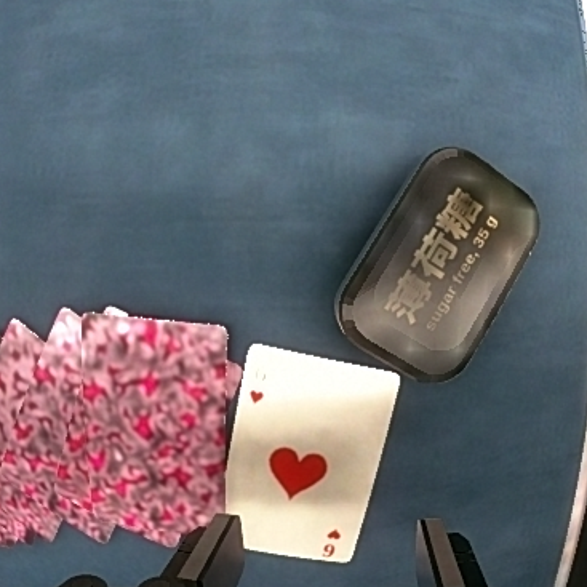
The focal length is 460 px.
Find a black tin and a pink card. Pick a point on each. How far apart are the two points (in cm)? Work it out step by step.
Black tin: at (439, 253), depth ≈ 14.2 cm
Pink card: at (131, 472), depth ≈ 14.7 cm
Offset across the image ≈ 13.9 cm
Depth offset = 14.7 - 14.2 = 0.5 cm
Distance = sqrt(offset across the image^2 + depth offset^2) = sqrt(13.9^2 + 0.5^2) = 13.9 cm
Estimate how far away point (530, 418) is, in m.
0.17
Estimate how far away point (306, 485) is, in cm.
15.9
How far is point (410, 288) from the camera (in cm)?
14.0
